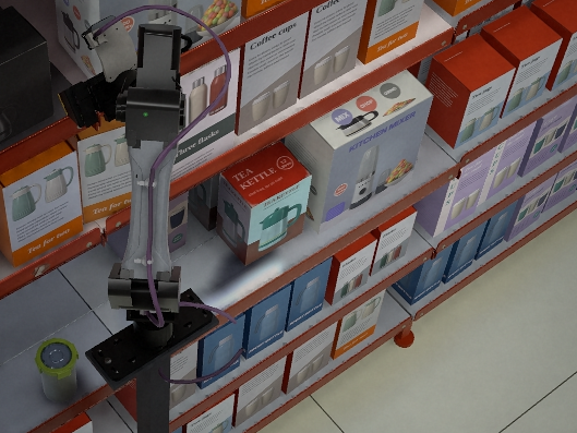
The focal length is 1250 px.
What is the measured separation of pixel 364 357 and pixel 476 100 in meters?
0.924

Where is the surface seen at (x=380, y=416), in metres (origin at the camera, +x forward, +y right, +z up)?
(3.233, 0.238, -0.518)

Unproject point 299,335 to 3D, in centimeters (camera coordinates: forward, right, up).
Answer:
(284.7, 2.5, -27.2)

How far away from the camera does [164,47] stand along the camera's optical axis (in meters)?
1.603

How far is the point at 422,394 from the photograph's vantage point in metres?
3.282

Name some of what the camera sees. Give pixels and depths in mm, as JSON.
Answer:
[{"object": "red topped box", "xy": [259, 201], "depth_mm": 2407}, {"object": "green rimmed container", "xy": [50, 364], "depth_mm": 2244}]

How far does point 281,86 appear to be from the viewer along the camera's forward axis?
230.8 centimetres

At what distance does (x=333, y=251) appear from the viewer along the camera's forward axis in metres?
2.614

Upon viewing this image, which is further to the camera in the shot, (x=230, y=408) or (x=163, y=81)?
(x=230, y=408)

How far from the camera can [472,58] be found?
8.864 feet

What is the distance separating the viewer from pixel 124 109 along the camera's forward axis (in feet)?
5.165

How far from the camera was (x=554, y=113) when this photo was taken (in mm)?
3025

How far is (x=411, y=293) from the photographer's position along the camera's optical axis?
10.705 feet

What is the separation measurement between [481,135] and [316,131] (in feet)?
1.829

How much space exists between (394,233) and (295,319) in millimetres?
302

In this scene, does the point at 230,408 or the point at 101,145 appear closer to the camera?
the point at 101,145

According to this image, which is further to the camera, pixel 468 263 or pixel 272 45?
pixel 468 263

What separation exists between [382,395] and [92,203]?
1.365m
